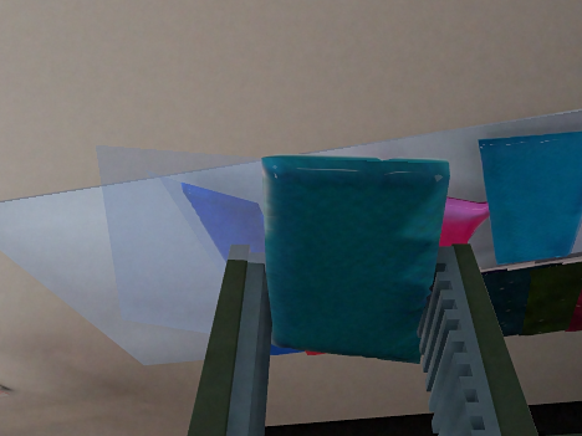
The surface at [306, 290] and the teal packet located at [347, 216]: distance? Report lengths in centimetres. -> About 2.3 centimetres apart.
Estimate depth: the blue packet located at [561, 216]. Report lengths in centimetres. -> The blue packet located at [561, 216] sits about 17.5 centimetres away.
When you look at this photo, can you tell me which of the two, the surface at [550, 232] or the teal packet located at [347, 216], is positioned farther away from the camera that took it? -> Probably the surface at [550, 232].
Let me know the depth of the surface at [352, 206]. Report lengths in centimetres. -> 7.9 centimetres, roughly.
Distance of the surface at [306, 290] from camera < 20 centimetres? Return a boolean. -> True
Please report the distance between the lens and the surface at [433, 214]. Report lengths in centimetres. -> I'd estimate 8.0 centimetres.
